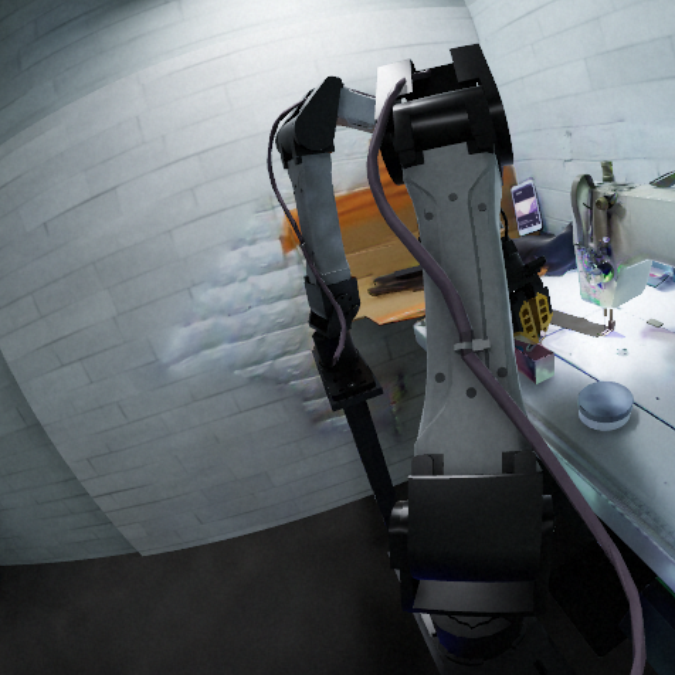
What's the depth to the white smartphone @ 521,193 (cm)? 98.1 centimeters
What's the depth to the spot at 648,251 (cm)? 32.7 centimeters
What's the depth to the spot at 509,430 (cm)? 16.9 centimeters
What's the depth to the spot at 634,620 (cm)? 10.3 centimeters
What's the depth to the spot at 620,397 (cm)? 34.6 centimeters
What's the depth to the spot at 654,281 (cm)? 56.4 centimeters
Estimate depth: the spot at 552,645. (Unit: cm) 17.9 centimeters
